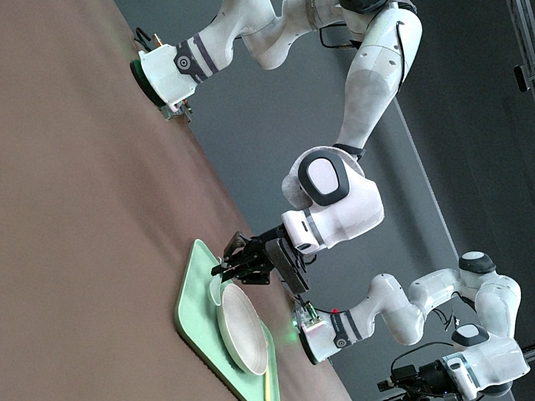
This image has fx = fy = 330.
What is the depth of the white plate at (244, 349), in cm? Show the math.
True size: about 19.4 cm
Opposite edges: (225, 285), (257, 375)
Apparent size = sqrt((257 - 225)^2 + (375 - 285)^2) = 96 px
Distance = focal length * true size / apparent size = 330 * 19.4 / 96 = 66.7 cm
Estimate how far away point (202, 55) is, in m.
0.884
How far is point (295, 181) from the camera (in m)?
0.685
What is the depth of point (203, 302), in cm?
64.4
